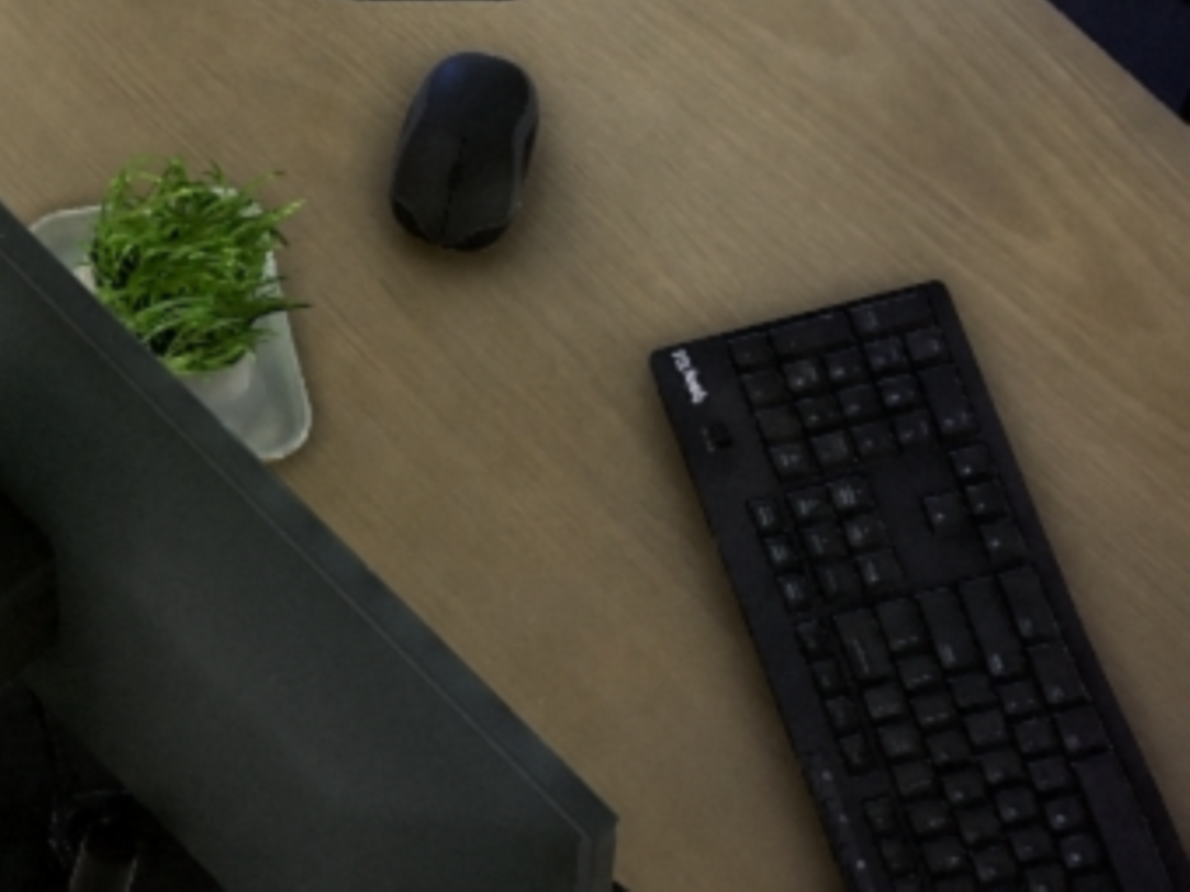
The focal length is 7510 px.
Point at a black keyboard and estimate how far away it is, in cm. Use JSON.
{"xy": [883, 662], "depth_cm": 326.5}
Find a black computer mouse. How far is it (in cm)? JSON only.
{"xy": [449, 159], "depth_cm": 337.4}
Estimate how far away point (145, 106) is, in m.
3.421
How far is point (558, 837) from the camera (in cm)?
272.4
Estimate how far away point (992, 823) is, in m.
3.228
